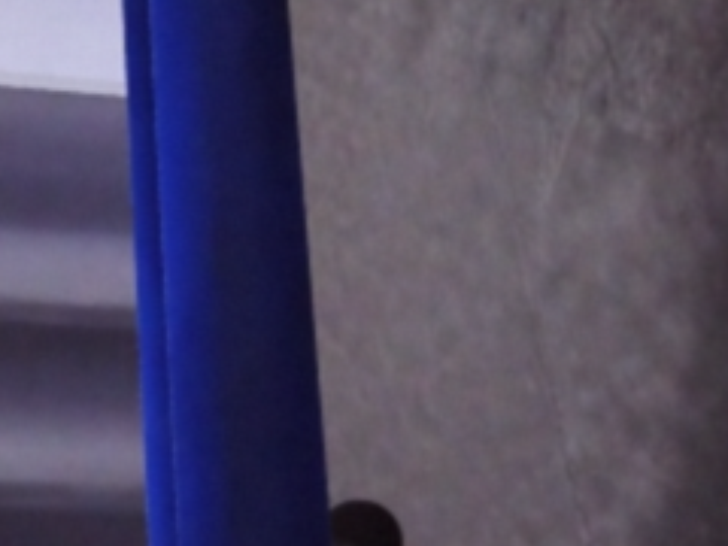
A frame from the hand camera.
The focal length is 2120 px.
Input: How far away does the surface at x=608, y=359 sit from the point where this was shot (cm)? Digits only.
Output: 52.4
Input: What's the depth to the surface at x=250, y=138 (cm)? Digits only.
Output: 11.5
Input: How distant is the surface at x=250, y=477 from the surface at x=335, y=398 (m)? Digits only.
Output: 0.609
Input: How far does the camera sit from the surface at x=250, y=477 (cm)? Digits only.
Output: 10.7
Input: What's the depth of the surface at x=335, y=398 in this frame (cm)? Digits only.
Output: 71.6
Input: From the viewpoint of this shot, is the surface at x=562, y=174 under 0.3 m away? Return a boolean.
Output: False
